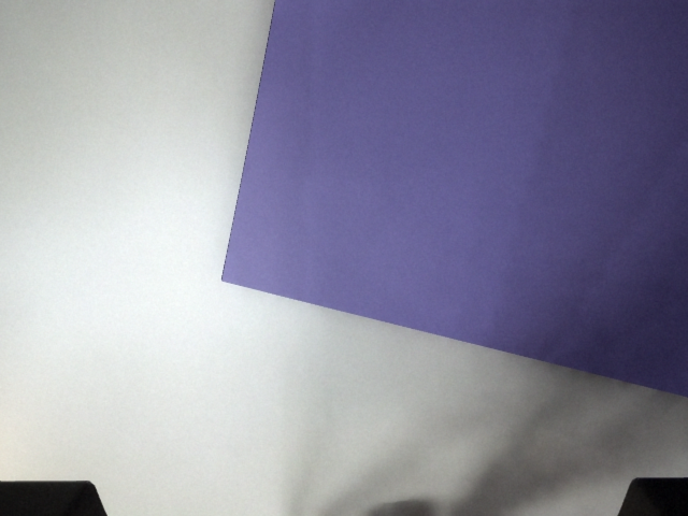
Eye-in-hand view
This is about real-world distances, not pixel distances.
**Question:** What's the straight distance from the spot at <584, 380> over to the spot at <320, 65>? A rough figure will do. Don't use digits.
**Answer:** Four inches

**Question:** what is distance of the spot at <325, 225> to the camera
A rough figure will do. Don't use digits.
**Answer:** Four inches

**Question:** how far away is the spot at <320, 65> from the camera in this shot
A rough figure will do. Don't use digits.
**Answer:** Three inches

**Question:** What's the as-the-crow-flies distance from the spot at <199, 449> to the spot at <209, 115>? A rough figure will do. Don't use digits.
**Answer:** Three inches

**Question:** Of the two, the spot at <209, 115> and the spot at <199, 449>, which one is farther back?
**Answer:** The spot at <199, 449>

